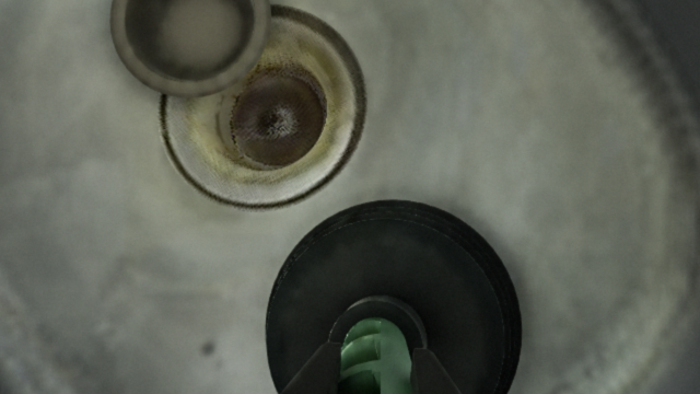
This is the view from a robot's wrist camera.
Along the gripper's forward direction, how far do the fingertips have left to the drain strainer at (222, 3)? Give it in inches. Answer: 8.3 in.
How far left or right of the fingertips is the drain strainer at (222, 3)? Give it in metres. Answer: Left: 0.078 m.
